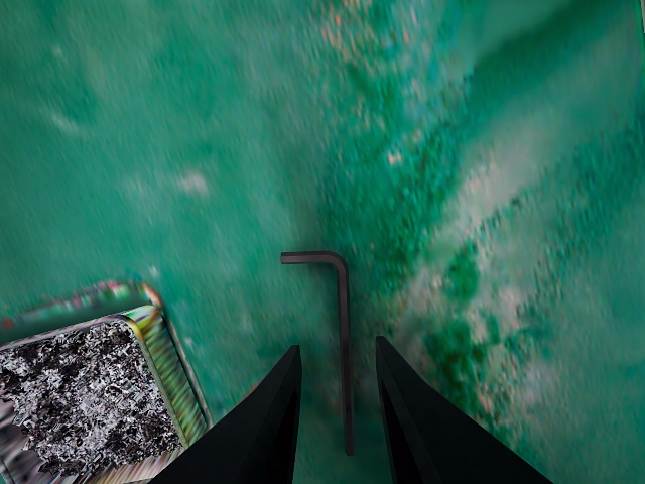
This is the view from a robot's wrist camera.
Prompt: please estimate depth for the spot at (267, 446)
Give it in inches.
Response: roughly 2.6 inches

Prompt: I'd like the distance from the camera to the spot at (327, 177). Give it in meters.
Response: roughly 0.121 meters

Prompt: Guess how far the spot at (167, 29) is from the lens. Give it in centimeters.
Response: roughly 11.6 centimeters

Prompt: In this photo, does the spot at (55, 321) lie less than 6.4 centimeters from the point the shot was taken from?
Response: no

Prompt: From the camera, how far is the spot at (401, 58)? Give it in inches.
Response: roughly 4.4 inches

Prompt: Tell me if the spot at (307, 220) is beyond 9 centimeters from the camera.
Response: yes

